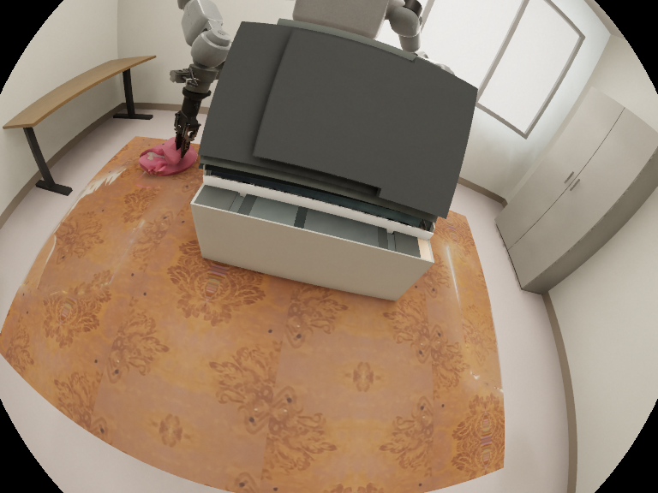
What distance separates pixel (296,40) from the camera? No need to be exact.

Roughly 29 centimeters.

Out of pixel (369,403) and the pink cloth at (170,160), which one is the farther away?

The pink cloth at (170,160) sits farther back.

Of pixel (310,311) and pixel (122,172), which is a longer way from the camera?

Farther: pixel (122,172)

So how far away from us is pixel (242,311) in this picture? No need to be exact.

I'd say 44 centimeters.

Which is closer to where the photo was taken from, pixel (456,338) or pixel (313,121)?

That's pixel (313,121).

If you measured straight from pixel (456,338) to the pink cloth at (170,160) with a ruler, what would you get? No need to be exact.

Looks like 88 centimeters.

